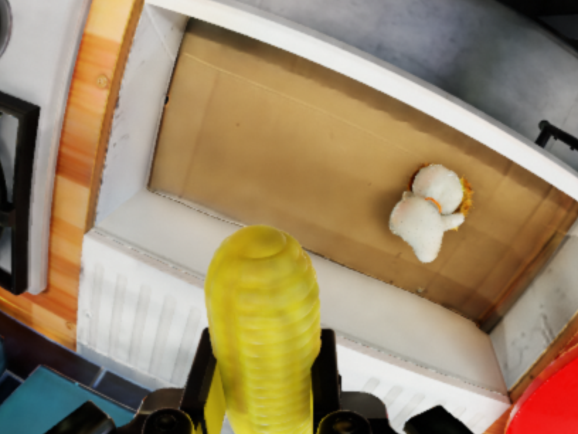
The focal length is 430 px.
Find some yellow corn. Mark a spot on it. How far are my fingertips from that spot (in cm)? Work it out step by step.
Where the fingertips would meet: pixel (271, 350), depth ≈ 13.4 cm
Yellow corn: pixel (275, 419), depth ≈ 11.3 cm
Forward = object depth - fingertip depth = 11.3 - 13.4 = -2.1 cm
Right of the fingertips ≈ 0.3 cm
Down from the fingertips ≈ 1.5 cm
Total distance = √(forward² + right² + down²) = √((-2.1)² + 0.3² + 1.5²) = 2.6 cm
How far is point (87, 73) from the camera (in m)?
0.199
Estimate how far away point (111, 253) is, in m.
0.253
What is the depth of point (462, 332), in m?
0.339
